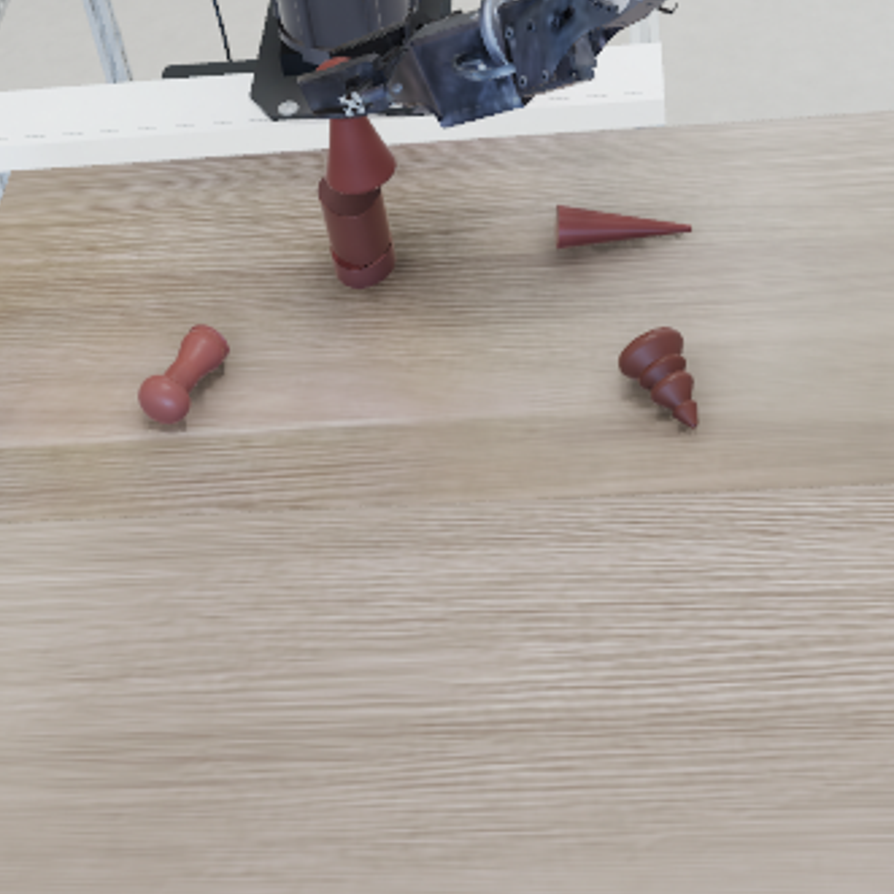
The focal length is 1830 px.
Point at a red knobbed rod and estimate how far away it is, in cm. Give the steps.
Location: (206, 352)
Edges: (151, 418), (213, 328)
Span in pixels = √((213 - 151)² + (418 - 328)²) = 109 px
Physical span ≈ 6.0 cm
Depth = focal length × physical span / span in pixels = 1830 × 6.0 / 109 = 100.7 cm
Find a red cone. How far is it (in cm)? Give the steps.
Location: (614, 225)
Edges: (553, 226), (691, 226)
Span in pixels = 691 - 553 = 138 px
Physical span ≈ 7.8 cm
Depth = focal length × physical span / span in pixels = 1830 × 7.8 / 138 = 103.4 cm
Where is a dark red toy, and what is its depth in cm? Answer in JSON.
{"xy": [657, 376], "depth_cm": 90.9}
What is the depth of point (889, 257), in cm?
98.3
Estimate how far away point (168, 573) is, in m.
0.711
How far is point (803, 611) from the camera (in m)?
0.663
